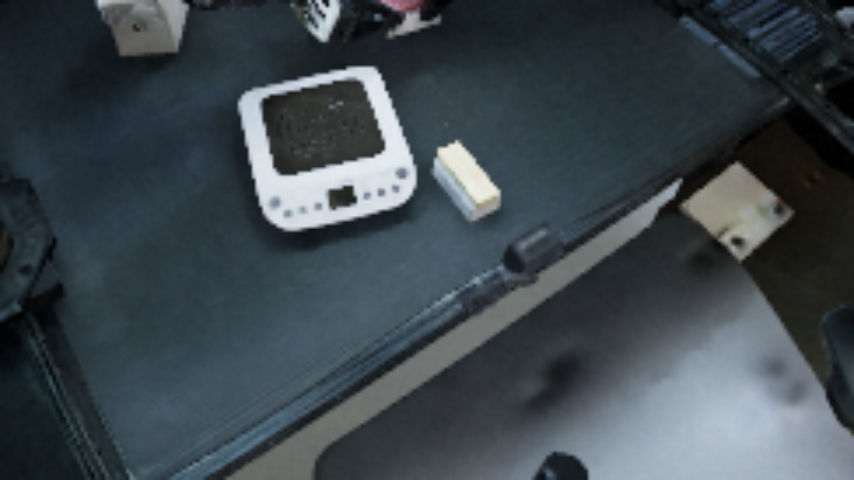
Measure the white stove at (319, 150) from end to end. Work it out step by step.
Real span ≈ 15.4 cm
Opposite edges: (252, 166), (402, 132)
Span in the image = √((402 − 252)² + (166 − 132)²) = 154 px
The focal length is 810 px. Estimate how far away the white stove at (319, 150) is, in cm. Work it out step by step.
Distance = focal length × real span / span in the image = 810 × 15.4 / 154 = 81.0 cm
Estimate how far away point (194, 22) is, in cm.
96.0
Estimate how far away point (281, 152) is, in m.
0.792
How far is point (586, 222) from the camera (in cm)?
78.8
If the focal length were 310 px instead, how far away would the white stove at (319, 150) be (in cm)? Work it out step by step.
Distance = focal length × real span / span in the image = 310 × 15.4 / 154 = 31.0 cm
